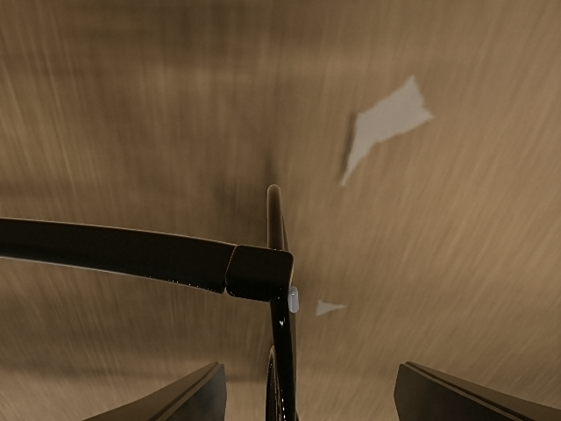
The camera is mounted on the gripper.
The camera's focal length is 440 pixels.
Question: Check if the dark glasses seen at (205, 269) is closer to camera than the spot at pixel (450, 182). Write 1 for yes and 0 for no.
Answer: 1

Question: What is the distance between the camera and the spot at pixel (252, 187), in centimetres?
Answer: 12.0 centimetres

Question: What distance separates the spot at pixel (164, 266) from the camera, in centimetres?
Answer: 7.1 centimetres

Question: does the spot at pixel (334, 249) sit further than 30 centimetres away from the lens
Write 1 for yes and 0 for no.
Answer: 0

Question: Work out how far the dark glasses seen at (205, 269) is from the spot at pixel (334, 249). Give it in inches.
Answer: 2.8 inches

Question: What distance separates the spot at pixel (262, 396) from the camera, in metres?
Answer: 0.206 metres

